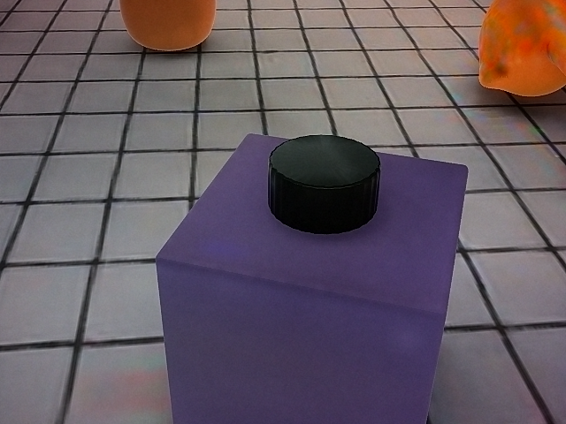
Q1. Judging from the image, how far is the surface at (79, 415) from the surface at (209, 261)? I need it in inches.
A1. around 3.4 inches

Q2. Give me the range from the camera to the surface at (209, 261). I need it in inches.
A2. around 6.7 inches

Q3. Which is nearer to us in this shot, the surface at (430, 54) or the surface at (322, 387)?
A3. the surface at (322, 387)

